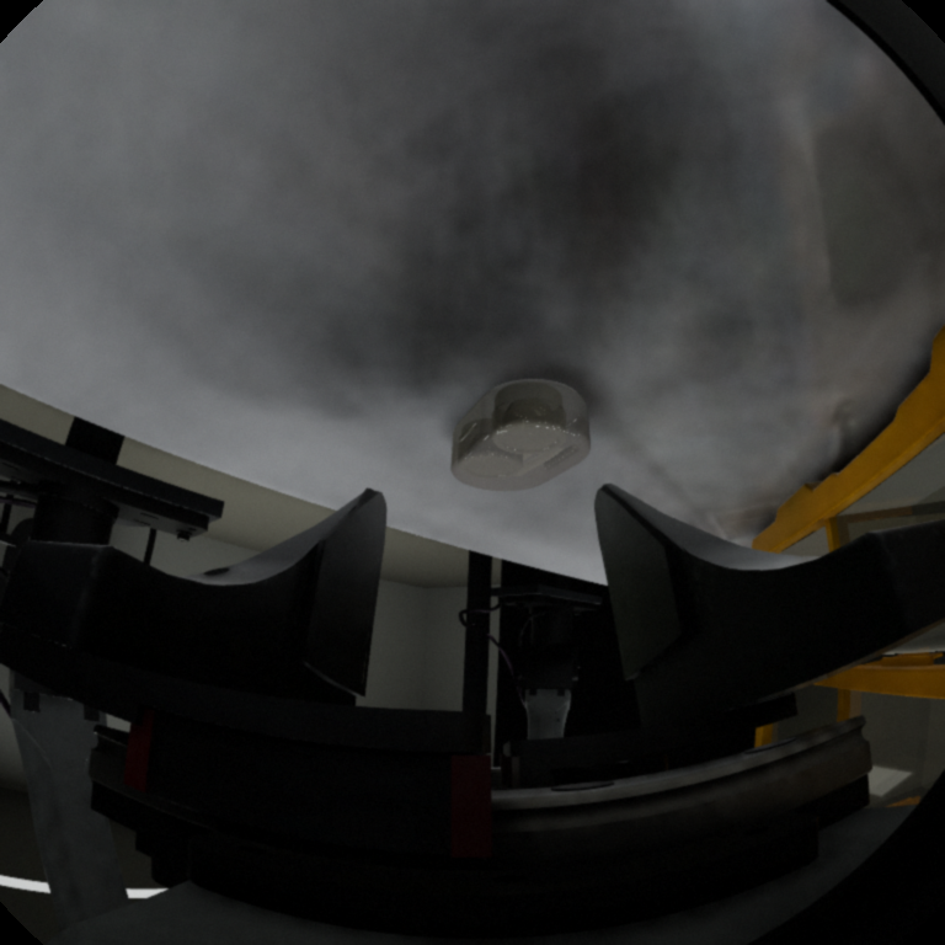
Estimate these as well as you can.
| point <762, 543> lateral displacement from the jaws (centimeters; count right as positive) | 22.0 |
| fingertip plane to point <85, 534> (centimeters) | 0.9 |
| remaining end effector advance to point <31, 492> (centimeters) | 2.0 |
